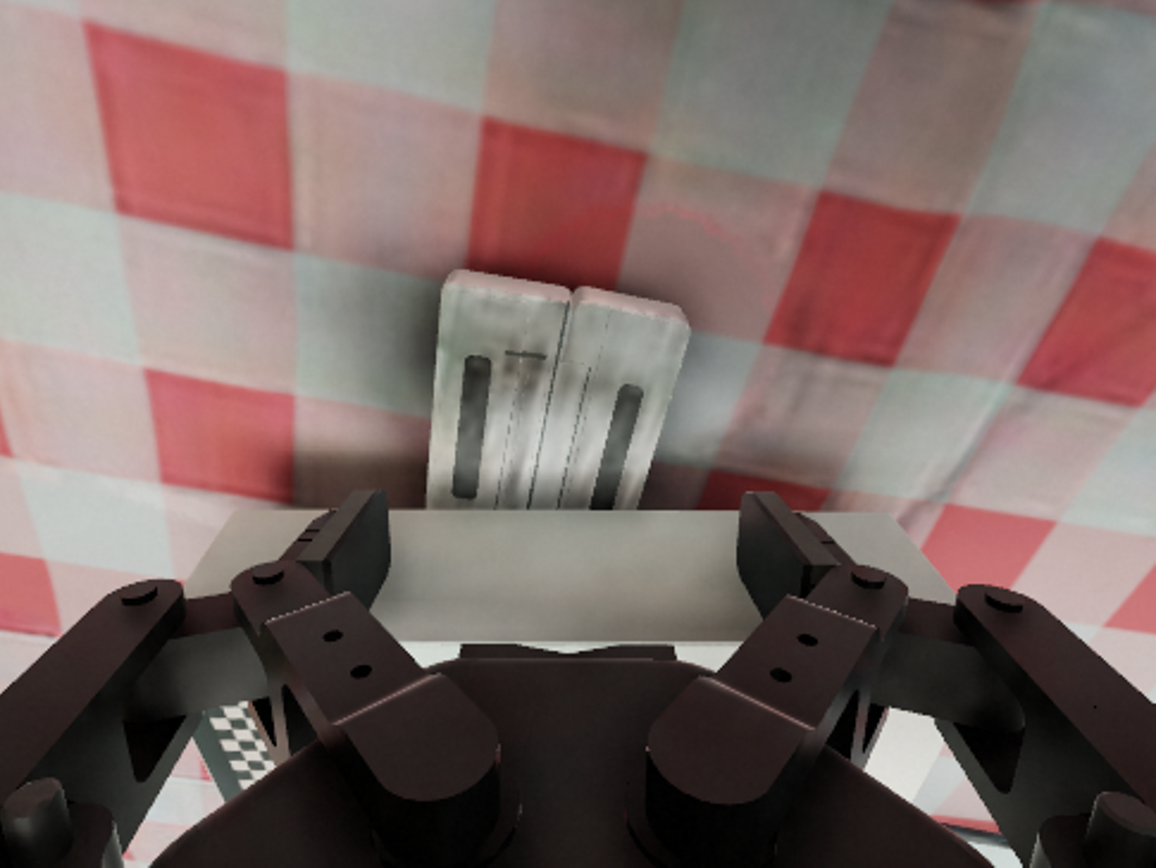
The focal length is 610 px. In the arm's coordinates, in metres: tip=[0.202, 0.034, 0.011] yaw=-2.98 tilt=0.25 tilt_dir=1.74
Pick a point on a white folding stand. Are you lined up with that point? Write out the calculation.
White folding stand: at (575, 392)
Where the gripper would land: (561, 474)
Error right in the picture ~ 0.003 m
Error up in the picture ~ 0.027 m
Picture right, in the arm's axes = (cos(yaw), sin(yaw)) = (cos(-2.98), sin(-2.98)) = (-0.987, -0.161)
Picture up, in the arm's axes = (-sin(yaw), cos(yaw)) = (0.161, -0.987)
Move = error right * picture right + error up * picture up = 0.003 * (-0.987, -0.161) + 0.027 * (0.161, -0.987) = (0.001, -0.027) m
Target = tip + move = (0.202, 0.034) + (0.001, -0.027) = (0.203, 0.007) m
Length of the move = sqrt(0.001**2 + (-0.027)**2) = 0.027 m
Lined up (within 0.02 m)? 0.027 >= 0.02, so no
